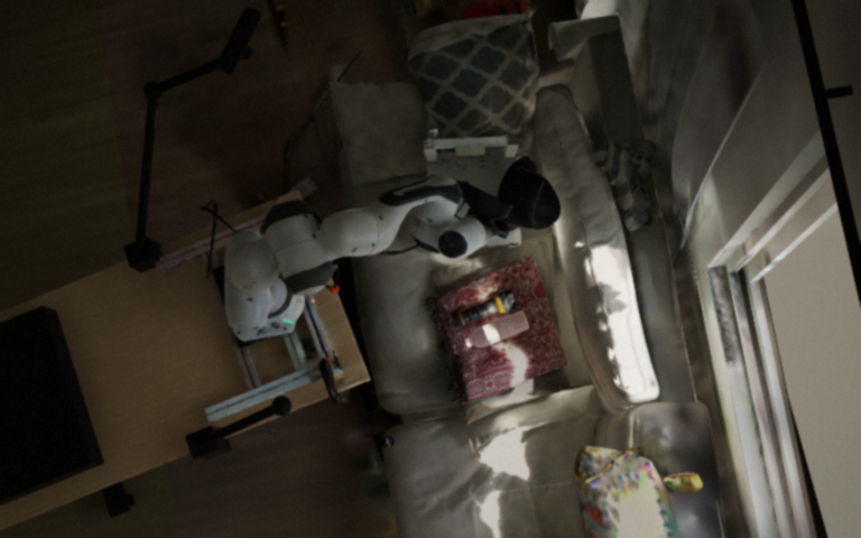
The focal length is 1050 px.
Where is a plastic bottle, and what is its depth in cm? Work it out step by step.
Location: (482, 337)
Endpoints: (469, 341), (526, 319)
Apparent span = sqrt((526 - 469)^2 + (341 - 319)^2) = 61 px
Real span: about 18.5 cm
Distance from the camera = focal length * real span / apparent span = 1050 * 18.5 / 61 = 318.4 cm
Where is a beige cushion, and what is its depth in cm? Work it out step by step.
Location: (370, 135)
Endpoints: (375, 83), (392, 176)
Apparent span = sqrt((392 - 375)^2 + (176 - 83)^2) = 95 px
Real span: about 31.0 cm
Distance from the camera = focal length * real span / apparent span = 1050 * 31.0 / 95 = 342.6 cm
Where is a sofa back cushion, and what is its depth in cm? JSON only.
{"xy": [610, 367], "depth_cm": 287.6}
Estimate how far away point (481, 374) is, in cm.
308.8
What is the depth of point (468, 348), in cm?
319.4
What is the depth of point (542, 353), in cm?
311.7
